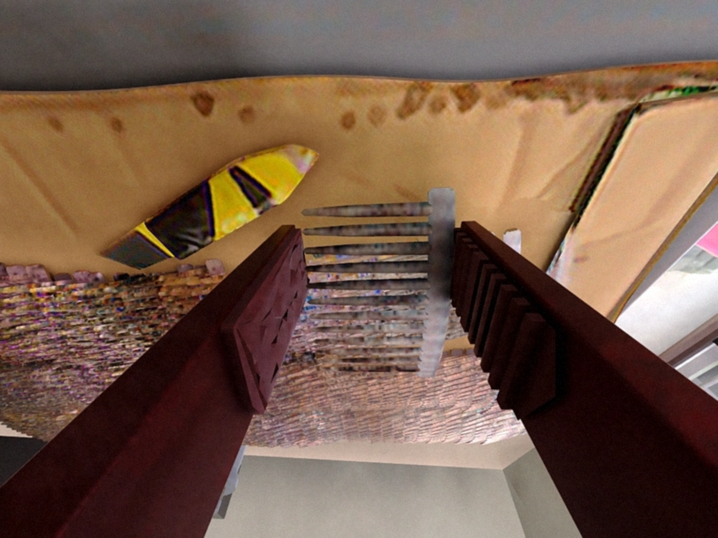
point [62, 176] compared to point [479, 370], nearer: Point [62, 176]
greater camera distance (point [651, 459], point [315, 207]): Point [315, 207]
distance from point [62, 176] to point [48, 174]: 5 millimetres
